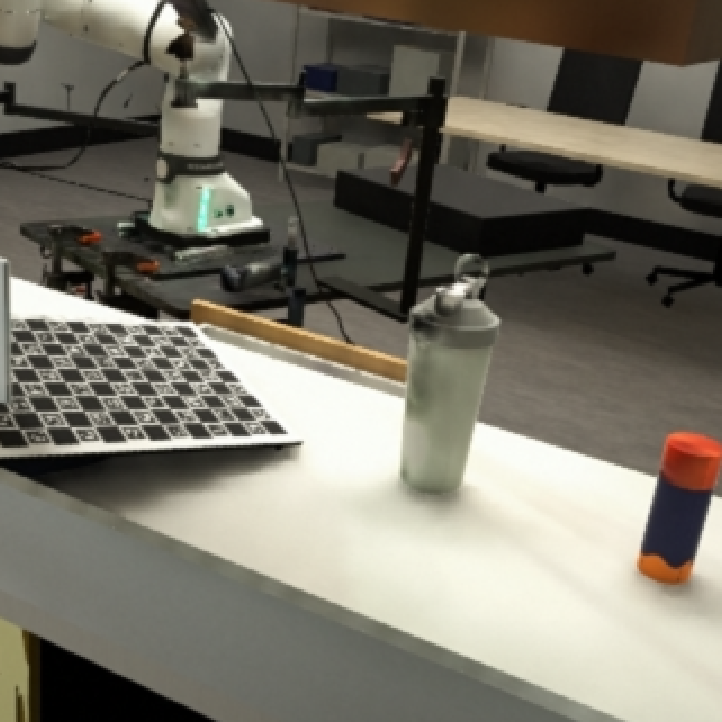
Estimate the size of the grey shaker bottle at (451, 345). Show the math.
Physical size ≈ 24.1 cm
Opposite edges: (442, 494), (457, 261)
Size in the image = √((457 - 442)² + (494 - 261)²) = 233 px
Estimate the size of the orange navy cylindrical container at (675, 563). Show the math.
Physical size ≈ 14.4 cm
Opposite edges: (661, 582), (698, 434)
Size in the image = √((698 - 661)² + (582 - 434)²) = 153 px
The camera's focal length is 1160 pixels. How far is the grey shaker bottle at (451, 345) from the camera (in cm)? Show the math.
Depth = focal length × physical size / size in the image = 1160 × 24.1 / 233 = 120.0 cm
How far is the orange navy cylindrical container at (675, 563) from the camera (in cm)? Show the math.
Depth = focal length × physical size / size in the image = 1160 × 14.4 / 153 = 109.2 cm
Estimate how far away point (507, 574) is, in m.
1.083
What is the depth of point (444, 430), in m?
1.179
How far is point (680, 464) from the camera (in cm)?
105.2
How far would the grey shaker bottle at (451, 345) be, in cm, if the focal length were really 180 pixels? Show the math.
Depth = focal length × physical size / size in the image = 180 × 24.1 / 233 = 18.6 cm
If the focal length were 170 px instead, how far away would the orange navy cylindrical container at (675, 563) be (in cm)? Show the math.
Depth = focal length × physical size / size in the image = 170 × 14.4 / 153 = 16.0 cm
